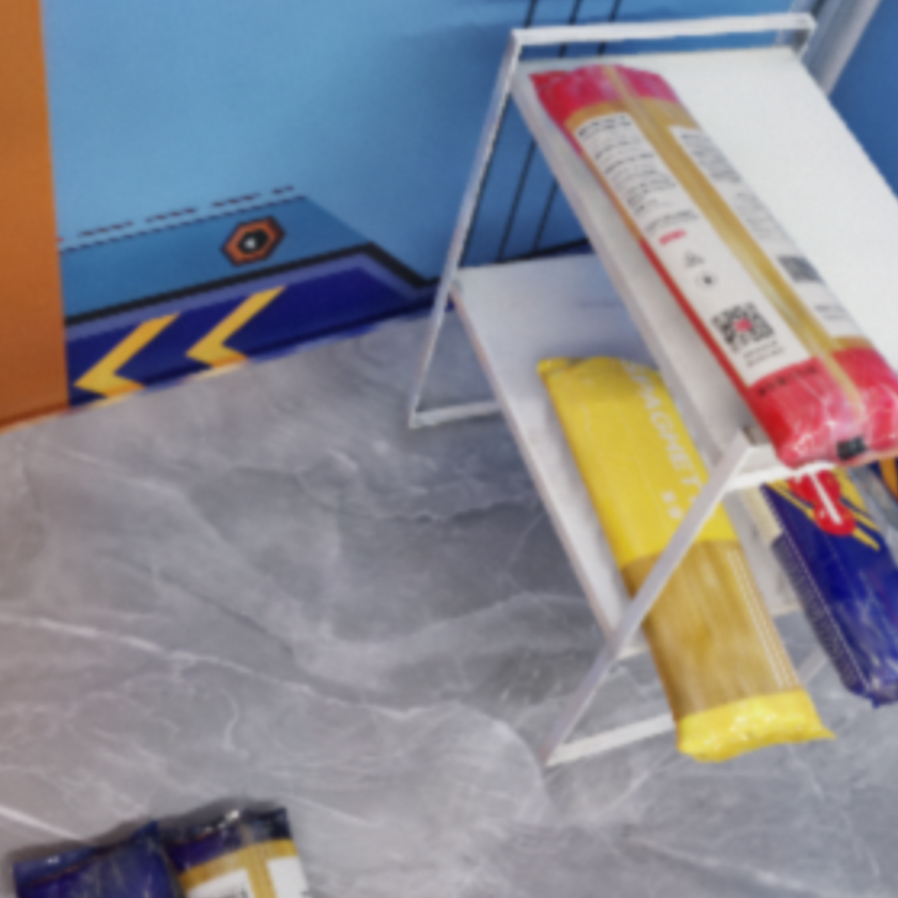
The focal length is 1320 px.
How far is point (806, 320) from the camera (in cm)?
60.8
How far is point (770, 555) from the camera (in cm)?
80.8
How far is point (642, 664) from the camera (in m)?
0.93
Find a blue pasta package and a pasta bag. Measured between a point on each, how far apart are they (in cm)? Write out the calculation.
Blue pasta package: pixel (860, 613), depth ≈ 75.3 cm
Pasta bag: pixel (671, 165), depth ≈ 67.1 cm
Gap in the image plane ≈ 26.4 cm
Depth gap = 75.3 - 67.1 = 8.2 cm
Distance = √(gap in the image plane² + depth gap²) = √(26.4² + 8.2²) = 27.6 cm
